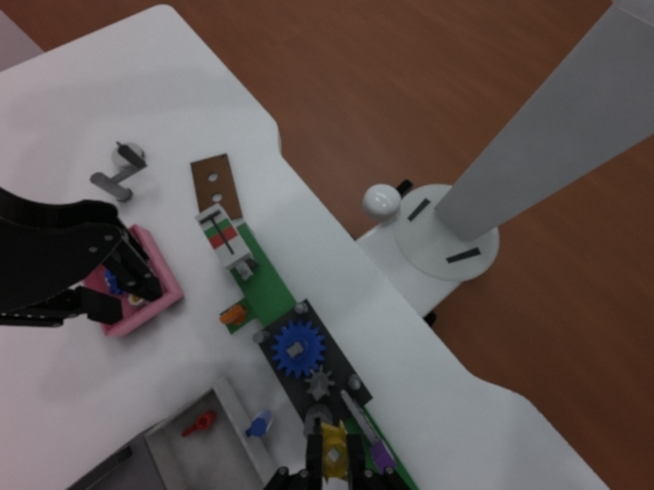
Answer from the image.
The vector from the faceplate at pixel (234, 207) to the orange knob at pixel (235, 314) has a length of 15 centimetres.
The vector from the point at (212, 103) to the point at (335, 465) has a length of 46 centimetres.
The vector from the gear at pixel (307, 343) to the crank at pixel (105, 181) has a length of 30 centimetres.
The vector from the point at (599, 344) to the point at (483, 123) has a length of 112 centimetres.
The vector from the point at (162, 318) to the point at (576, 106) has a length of 63 centimetres.
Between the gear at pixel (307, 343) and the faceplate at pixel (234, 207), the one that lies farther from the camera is the faceplate.
